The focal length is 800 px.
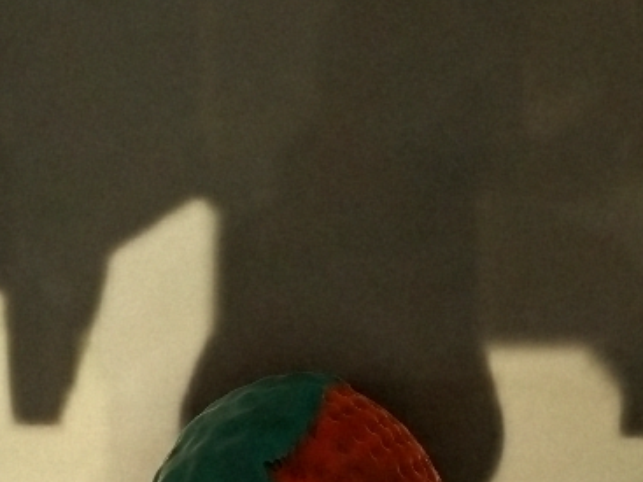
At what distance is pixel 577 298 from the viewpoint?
0.389 feet

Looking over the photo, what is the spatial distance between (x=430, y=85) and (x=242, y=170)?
29 millimetres

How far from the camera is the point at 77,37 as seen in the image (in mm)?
111

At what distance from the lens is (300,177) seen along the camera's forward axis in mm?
115

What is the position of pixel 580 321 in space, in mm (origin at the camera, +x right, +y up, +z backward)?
(38, -12, -119)

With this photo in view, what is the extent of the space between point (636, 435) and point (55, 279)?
0.091 m

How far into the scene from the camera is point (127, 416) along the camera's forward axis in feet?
0.399

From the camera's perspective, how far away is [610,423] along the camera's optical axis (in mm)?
122

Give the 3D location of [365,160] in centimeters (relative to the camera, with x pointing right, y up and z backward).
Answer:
(0.6, 1.1, -11.5)

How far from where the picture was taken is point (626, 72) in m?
0.113

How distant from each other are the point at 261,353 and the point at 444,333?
27mm

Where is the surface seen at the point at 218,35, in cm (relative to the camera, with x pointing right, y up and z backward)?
(-1.4, 2.8, -11.2)

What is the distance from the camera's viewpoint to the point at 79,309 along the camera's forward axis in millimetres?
118

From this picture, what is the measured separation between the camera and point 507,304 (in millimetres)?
119

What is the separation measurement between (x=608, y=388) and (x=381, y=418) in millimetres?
40

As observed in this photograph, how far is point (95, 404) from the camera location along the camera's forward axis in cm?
12.1

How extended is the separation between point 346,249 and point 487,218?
0.021 m
